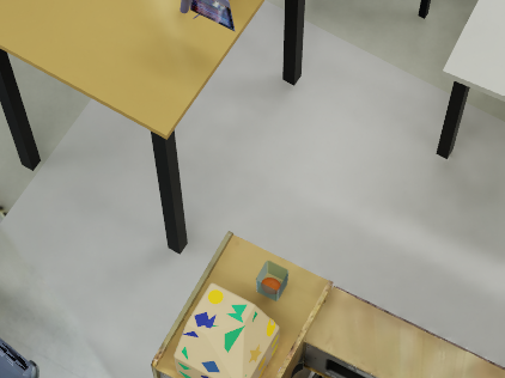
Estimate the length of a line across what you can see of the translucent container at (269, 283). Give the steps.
Real size ≈ 8.3 cm
Edges: (264, 295), (279, 265)
Size in the image = sqrt((279 - 264)^2 + (295 - 265)^2) = 34 px
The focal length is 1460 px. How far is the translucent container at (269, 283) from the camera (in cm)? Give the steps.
Distance = focal length * real size / size in the image = 1460 * 8.3 / 34 = 356.4 cm
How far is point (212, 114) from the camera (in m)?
4.780
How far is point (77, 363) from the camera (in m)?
4.456
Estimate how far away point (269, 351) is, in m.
3.306
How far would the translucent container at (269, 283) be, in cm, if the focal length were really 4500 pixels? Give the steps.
Distance = focal length * real size / size in the image = 4500 * 8.3 / 34 = 1098.5 cm
